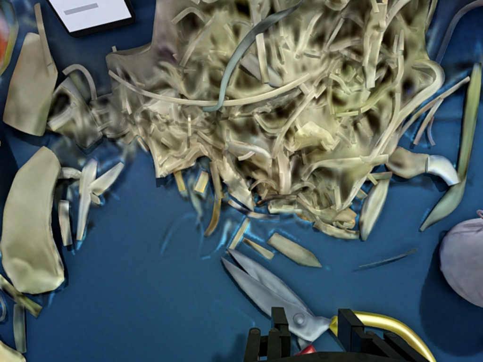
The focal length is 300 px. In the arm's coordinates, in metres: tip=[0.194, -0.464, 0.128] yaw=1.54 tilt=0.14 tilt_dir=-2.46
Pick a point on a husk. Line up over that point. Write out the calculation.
Husk: pixel (24, 110)
Where the gripper would land: (296, 283)
Offset right in the picture: about -0.270 m
Offset up in the picture: about 0.160 m
Picture right, in the arm's axes = (cos(yaw), sin(yaw)) = (cos(1.54), sin(1.54)) = (0.031, 1.000)
Picture up, in the arm's axes = (-sin(yaw), cos(yaw)) = (-1.000, 0.031)
Move = offset right * picture right + offset up * picture up = -0.270 * (0.031, 1.000) + 0.160 * (-1.000, 0.031) = (-0.168, -0.265) m
Goal = tip + move = (0.194, -0.464) + (-0.168, -0.265) = (0.026, -0.729) m
Length of the move = sqrt((-0.168)^2 + (-0.265)^2) = 0.314 m
Lined up before the move (within 0.02 m)? 0.314 >= 0.02, so no
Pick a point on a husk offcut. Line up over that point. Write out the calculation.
Husk offcut: pixel (306, 259)
Where the gripper would land: (296, 283)
Offset right in the picture: about 0.009 m
Offset up in the picture: about 0.023 m
Picture right, in the arm's axes = (cos(yaw), sin(yaw)) = (cos(1.54), sin(1.54)) = (0.031, 1.000)
Picture up, in the arm's axes = (-sin(yaw), cos(yaw)) = (-1.000, 0.031)
Move = offset right * picture right + offset up * picture up = 0.009 * (0.031, 1.000) + 0.023 * (-1.000, 0.031) = (-0.023, 0.010) m
Goal = tip + move = (0.194, -0.464) + (-0.023, 0.010) = (0.171, -0.454) m
Length of the move = sqrt((-0.023)^2 + 0.010^2) = 0.025 m
Lined up before the move (within 0.02 m)? 0.025 >= 0.02, so no
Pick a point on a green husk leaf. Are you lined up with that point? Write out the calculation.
Green husk leaf: pixel (443, 208)
Where the gripper would land: (296, 283)
Offset right in the picture: about 0.127 m
Offset up in the picture: about 0.073 m
Picture right, in the arm's axes = (cos(yaw), sin(yaw)) = (cos(1.54), sin(1.54)) = (0.031, 1.000)
Picture up, in the arm's axes = (-sin(yaw), cos(yaw)) = (-1.000, 0.031)
Move = offset right * picture right + offset up * picture up = 0.127 * (0.031, 1.000) + 0.073 * (-1.000, 0.031) = (-0.069, 0.129) m
Goal = tip + move = (0.194, -0.464) + (-0.069, 0.129) = (0.125, -0.335) m
Length of the move = sqrt((-0.069)^2 + 0.129^2) = 0.146 m
Lined up (within 0.02 m)? 0.146 >= 0.02, so no
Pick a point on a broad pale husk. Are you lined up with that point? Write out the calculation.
Broad pale husk: pixel (24, 228)
Where the gripper would land: (296, 283)
Offset right in the picture: about -0.255 m
Offset up in the picture: about 0.043 m
Picture right, in the arm's axes = (cos(yaw), sin(yaw)) = (cos(1.54), sin(1.54)) = (0.031, 1.000)
Picture up, in the arm's axes = (-sin(yaw), cos(yaw)) = (-1.000, 0.031)
Move = offset right * picture right + offset up * picture up = -0.255 * (0.031, 1.000) + 0.043 * (-1.000, 0.031) = (-0.051, -0.254) m
Goal = tip + move = (0.194, -0.464) + (-0.051, -0.254) = (0.143, -0.718) m
Length of the move = sqrt((-0.051)^2 + (-0.254)^2) = 0.259 m
Lined up (within 0.02 m)? 0.259 >= 0.02, so no
